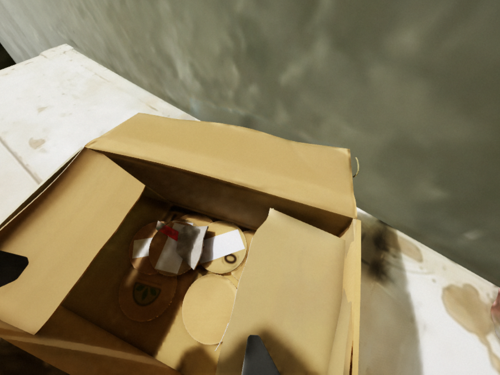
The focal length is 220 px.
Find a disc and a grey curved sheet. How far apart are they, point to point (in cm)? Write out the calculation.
Disc: pixel (136, 300), depth: about 21.0 cm
Grey curved sheet: pixel (189, 234), depth: about 23.6 cm
Difference in the image plane: about 7.2 cm
Depth difference = 23.6 - 21.0 = 2.6 cm
Straight-line distance = sqrt(difference in the image plane^2 + depth difference^2) = sqrt(7.2^2 + 2.6^2) = 7.7 cm
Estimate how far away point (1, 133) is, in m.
0.360
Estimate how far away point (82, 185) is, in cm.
19.3
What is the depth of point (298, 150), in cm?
20.8
